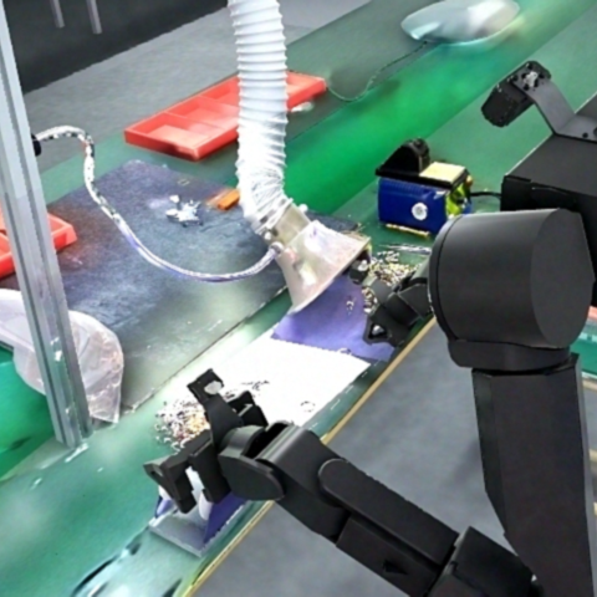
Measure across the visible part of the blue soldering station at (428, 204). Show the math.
Physical size ≈ 19.7 cm
Edge pixels: (378, 207), (471, 202)
Size in the image = √((471 − 378)² + (207 − 202)²) = 93 px
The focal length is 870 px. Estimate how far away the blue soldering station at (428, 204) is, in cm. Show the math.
Depth = focal length × physical size ÷ size in the image = 870 × 19.7 ÷ 93 = 184.3 cm
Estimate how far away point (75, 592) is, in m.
1.117
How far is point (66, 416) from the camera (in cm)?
130.5
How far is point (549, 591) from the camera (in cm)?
79.1
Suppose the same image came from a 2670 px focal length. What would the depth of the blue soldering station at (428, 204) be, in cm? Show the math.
Depth = focal length × physical size ÷ size in the image = 2670 × 19.7 ÷ 93 = 565.6 cm
